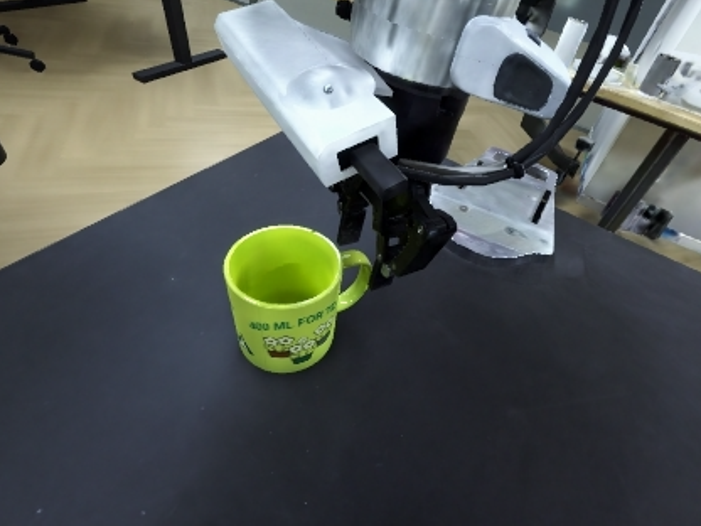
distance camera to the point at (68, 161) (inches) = 67.0
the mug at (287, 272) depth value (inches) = 14.3
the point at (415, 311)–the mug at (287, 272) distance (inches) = 5.4
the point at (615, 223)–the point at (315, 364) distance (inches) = 63.4
